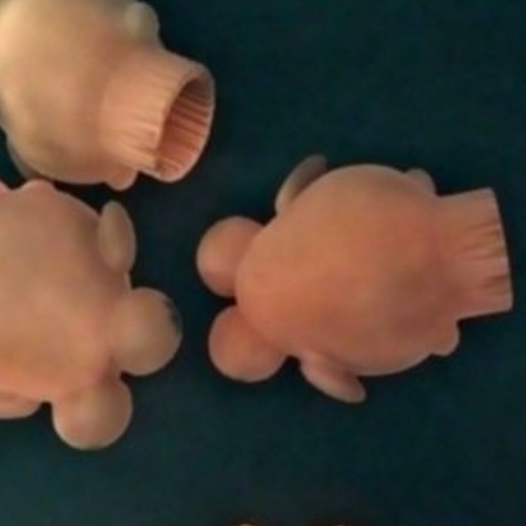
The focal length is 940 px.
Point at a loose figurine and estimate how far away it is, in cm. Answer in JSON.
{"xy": [18, 71], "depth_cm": 13.0}
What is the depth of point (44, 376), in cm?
13.0
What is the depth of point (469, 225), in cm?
12.9
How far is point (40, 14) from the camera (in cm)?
12.9
